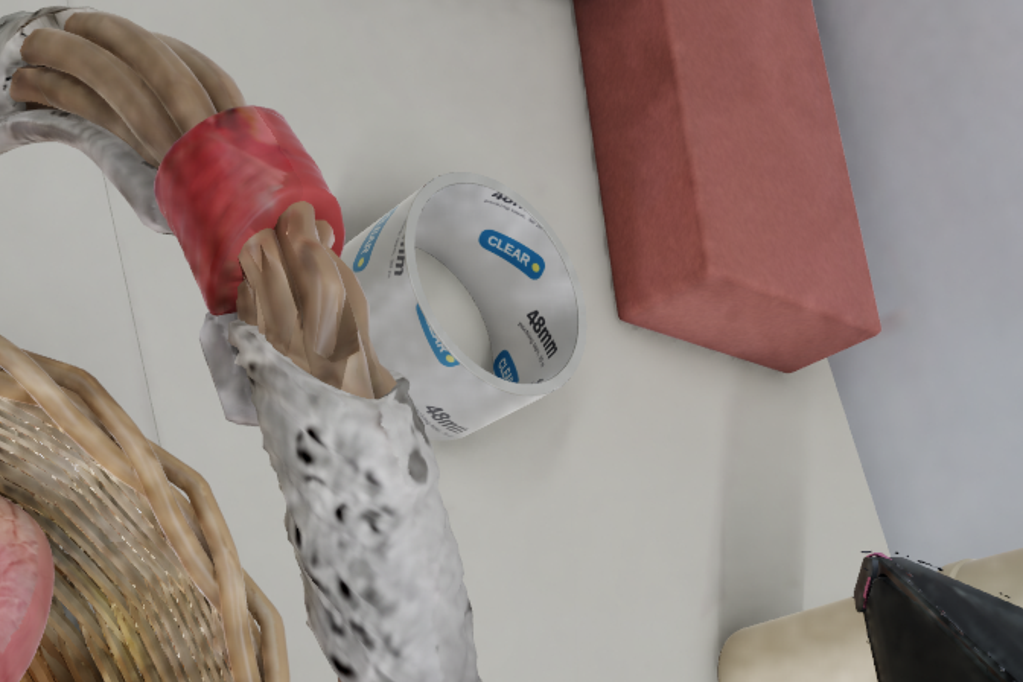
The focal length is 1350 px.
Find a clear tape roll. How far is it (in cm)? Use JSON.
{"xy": [521, 256], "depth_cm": 51.3}
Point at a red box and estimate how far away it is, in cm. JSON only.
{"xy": [740, 204], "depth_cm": 57.6}
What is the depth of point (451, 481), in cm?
50.0
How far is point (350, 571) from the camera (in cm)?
11.6
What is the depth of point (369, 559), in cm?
11.6
